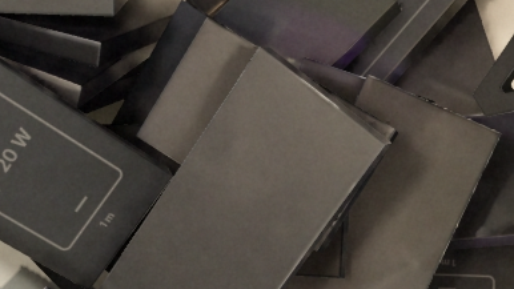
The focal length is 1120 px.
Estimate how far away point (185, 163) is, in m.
0.68
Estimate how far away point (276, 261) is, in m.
0.67
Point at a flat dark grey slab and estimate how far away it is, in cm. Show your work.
Location: (243, 180)
Opposite edges: (177, 171), (302, 263)
Apparent size = sqrt((302 - 177)**2 + (263 - 171)**2) = 155 px
Real size ~ 9.6 cm
Distance from the camera = focal length * real size / apparent size = 1120 * 9.6 / 155 = 69.4 cm
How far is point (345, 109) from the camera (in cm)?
64.5
